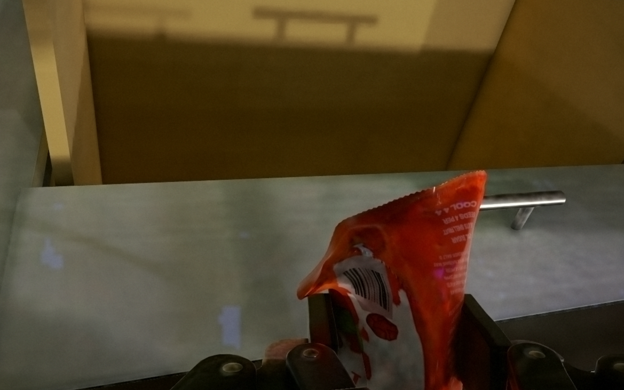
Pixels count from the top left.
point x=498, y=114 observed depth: 72 centimetres
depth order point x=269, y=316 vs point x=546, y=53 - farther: point x=546, y=53
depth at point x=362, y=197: 38 centimetres
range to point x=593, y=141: 57 centimetres
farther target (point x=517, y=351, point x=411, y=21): point x=411, y=21
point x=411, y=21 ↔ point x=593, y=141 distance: 27 centimetres
